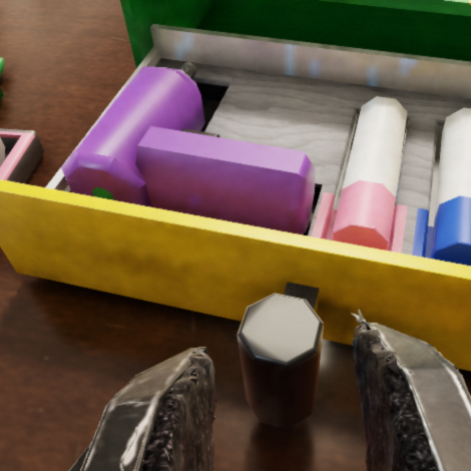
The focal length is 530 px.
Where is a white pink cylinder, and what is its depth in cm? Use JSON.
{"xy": [371, 141], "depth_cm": 16.8}
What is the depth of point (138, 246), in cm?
13.5
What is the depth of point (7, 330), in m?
0.156
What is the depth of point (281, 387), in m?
0.106
